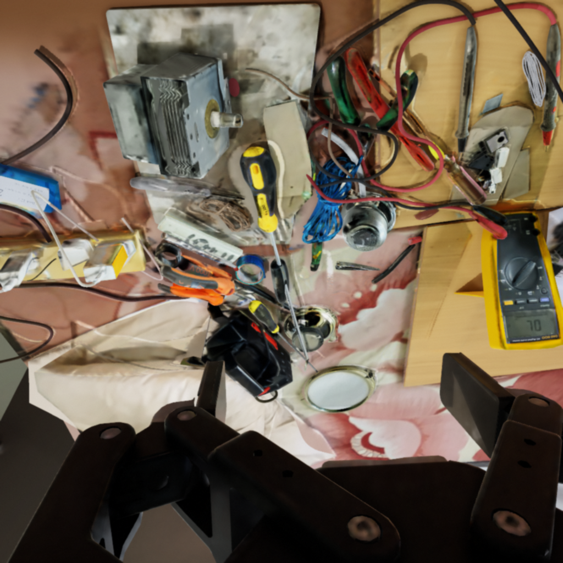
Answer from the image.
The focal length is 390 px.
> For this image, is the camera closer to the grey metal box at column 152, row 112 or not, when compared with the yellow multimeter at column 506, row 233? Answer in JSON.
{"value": true}
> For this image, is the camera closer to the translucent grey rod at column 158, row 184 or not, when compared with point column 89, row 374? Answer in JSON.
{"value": true}
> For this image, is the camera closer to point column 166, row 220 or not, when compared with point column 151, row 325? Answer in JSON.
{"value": true}
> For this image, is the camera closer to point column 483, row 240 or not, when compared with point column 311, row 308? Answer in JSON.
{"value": true}
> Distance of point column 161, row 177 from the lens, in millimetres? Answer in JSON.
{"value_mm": 522}
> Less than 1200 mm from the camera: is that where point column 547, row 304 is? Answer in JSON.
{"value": true}
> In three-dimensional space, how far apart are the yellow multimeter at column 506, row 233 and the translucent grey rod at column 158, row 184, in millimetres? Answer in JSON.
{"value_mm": 484}
